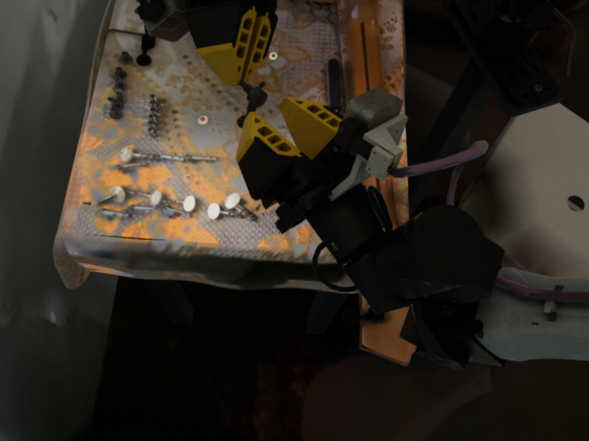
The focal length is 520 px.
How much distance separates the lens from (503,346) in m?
0.391

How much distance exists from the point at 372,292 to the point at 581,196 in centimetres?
69.3

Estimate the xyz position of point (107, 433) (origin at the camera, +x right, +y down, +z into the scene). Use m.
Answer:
(-0.361, 0.412, 0.996)

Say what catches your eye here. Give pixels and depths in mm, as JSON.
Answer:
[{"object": "black handled screwdriver", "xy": [335, 98], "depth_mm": 673}, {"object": "black jointed hardware", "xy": [149, 42], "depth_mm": 697}]

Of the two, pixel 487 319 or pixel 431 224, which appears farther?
pixel 487 319

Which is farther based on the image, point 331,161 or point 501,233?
point 501,233

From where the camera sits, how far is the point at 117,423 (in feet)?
3.448

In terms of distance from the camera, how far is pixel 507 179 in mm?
940

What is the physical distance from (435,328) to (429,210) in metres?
0.118

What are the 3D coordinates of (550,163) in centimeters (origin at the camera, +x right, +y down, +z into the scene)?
(47.2, -10.6, 95.9)

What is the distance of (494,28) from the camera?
2.290 ft

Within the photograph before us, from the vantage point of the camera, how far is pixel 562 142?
3.211 feet

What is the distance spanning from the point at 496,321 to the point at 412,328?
6.9 cm

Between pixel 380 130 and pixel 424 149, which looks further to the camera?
pixel 424 149

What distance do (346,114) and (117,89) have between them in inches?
15.40

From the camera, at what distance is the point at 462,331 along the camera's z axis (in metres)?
0.399

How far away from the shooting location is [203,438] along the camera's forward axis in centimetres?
105.7

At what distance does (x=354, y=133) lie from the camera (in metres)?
0.370
